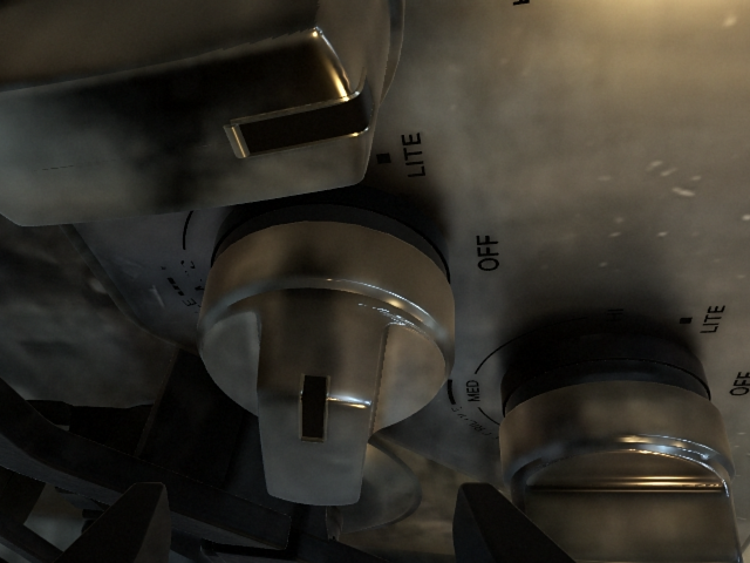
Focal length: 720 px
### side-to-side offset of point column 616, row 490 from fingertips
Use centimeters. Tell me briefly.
5.7 centimetres to the right or so.

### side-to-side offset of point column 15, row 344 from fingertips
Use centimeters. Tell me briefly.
10.1 centimetres to the left or so.

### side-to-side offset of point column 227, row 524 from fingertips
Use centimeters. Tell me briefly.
1.8 centimetres to the left or so.

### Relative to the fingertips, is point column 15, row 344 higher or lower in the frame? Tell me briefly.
Point column 15, row 344 is higher in the frame.

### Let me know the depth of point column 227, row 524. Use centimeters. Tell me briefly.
About 16.6 centimetres.

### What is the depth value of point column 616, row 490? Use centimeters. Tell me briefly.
Roughly 13.4 centimetres.

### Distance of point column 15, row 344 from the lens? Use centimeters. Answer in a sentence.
It's roughly 25.3 centimetres from the lens.

